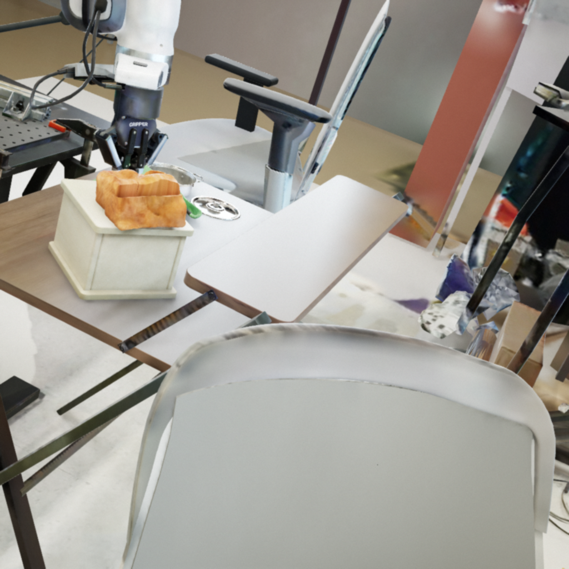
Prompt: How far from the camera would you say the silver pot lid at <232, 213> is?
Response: 1.55 metres

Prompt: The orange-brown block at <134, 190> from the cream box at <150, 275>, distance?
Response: 0.13 metres

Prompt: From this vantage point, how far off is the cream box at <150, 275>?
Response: 1.16 metres

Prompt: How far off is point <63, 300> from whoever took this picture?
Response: 1.10 metres

